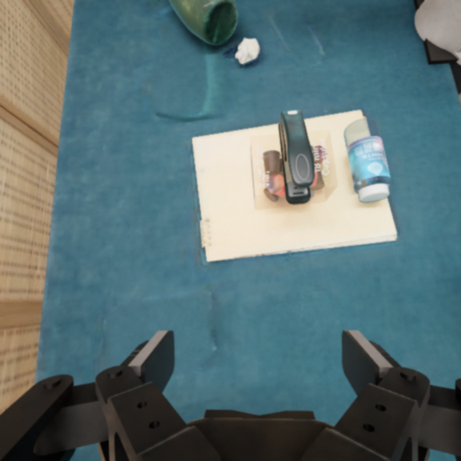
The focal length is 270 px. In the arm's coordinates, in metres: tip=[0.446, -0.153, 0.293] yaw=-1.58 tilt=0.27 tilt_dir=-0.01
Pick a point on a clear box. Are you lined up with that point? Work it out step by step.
Clear box: pixel (266, 150)
Going straight down, the gripper lands at: (255, 313)
Error right in the picture ≈ 0.018 m
Error up in the picture ≈ 0.223 m
Picture right, in the arm's axes = (cos(yaw), sin(yaw)) = (cos(-1.58), sin(-1.58)) = (-0.009, -1.000)
Picture up, in the arm's axes = (-sin(yaw), cos(yaw)) = (1.000, -0.009)
Move = error right · picture right + error up · picture up = 0.018 · (-0.009, -1.000) + 0.223 · (1.000, -0.009) = (0.223, -0.020) m
New position = tip + move = (0.446, -0.153) + (0.223, -0.020) = (0.669, -0.173) m
Length of the move = √(0.223² + (-0.020)²) = 0.224 m
Lined up (within 0.02 m)? 0.224 ≥ 0.02, so no
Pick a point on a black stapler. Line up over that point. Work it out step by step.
Black stapler: pixel (299, 174)
Going straight down, the gripper lands at: (255, 313)
Error right in the picture ≈ 0.054 m
Error up in the picture ≈ 0.162 m
Picture right, in the arm's axes = (cos(yaw), sin(yaw)) = (cos(-1.58), sin(-1.58)) = (-0.009, -1.000)
Picture up, in the arm's axes = (-sin(yaw), cos(yaw)) = (1.000, -0.009)
Move = error right · picture right + error up · picture up = 0.054 · (-0.009, -1.000) + 0.162 · (1.000, -0.009) = (0.162, -0.055) m
New position = tip + move = (0.446, -0.153) + (0.162, -0.055) = (0.608, -0.208) m
Length of the move = √(0.162² + (-0.055)²) = 0.171 m
Lined up before the move (within 0.02 m)? 0.171 ≥ 0.02, so no
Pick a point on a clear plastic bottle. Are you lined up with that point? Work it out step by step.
Clear plastic bottle: pixel (369, 143)
Going straight down, the gripper lands at: (255, 313)
Error right in the picture ≈ 0.169 m
Error up in the picture ≈ 0.240 m
Picture right, in the arm's axes = (cos(yaw), sin(yaw)) = (cos(-1.58), sin(-1.58)) = (-0.009, -1.000)
Picture up, in the arm's axes = (-sin(yaw), cos(yaw)) = (1.000, -0.009)
Move = error right · picture right + error up · picture up = 0.169 · (-0.009, -1.000) + 0.240 · (1.000, -0.009) = (0.238, -0.171) m
New position = tip + move = (0.446, -0.153) + (0.238, -0.171) = (0.684, -0.324) m
Length of the move = √(0.238² + (-0.171)²) = 0.293 m
Lined up (within 0.02 m)? 0.293 ≥ 0.02, so no
